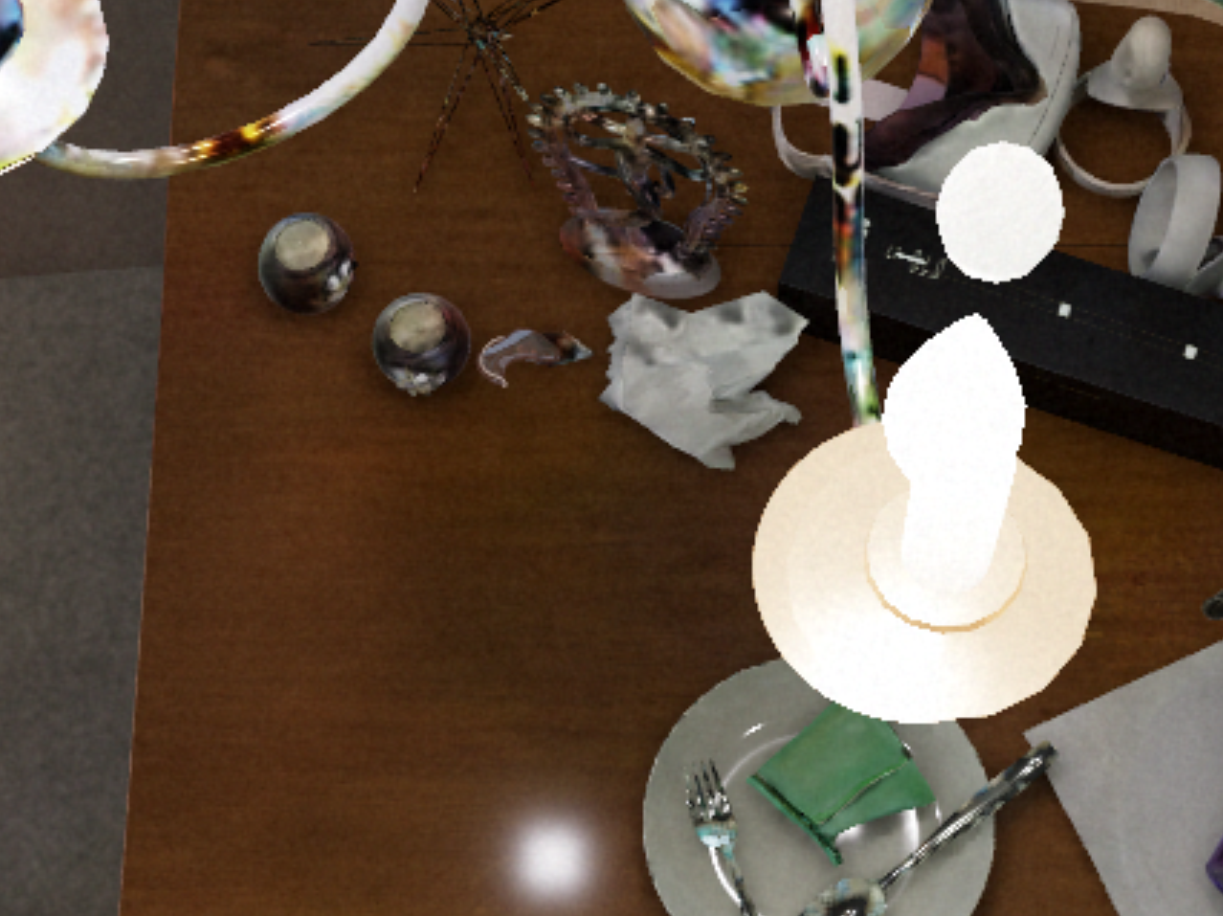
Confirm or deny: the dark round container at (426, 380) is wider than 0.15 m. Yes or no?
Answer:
no
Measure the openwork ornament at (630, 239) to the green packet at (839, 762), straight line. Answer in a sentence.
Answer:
The openwork ornament at (630, 239) and the green packet at (839, 762) sit about 0.39 m from each other.
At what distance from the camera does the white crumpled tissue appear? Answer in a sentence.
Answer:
The photo places the white crumpled tissue at a depth of 1.84 m.
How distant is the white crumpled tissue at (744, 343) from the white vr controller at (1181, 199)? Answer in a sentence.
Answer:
As the crow flies, the white vr controller at (1181, 199) to the white crumpled tissue at (744, 343) is 0.30 m.
